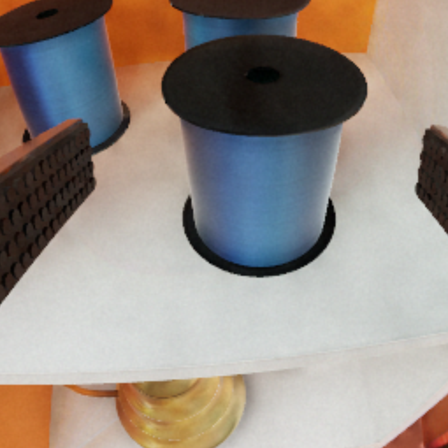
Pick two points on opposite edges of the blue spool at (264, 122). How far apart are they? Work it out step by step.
Actual size ≈ 12.8 cm
Endpoints: (264, 35), (264, 277)
Size in the image = 277 - 35 = 242 px
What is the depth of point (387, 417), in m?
0.42
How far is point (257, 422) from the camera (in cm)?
46.8
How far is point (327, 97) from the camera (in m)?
0.18
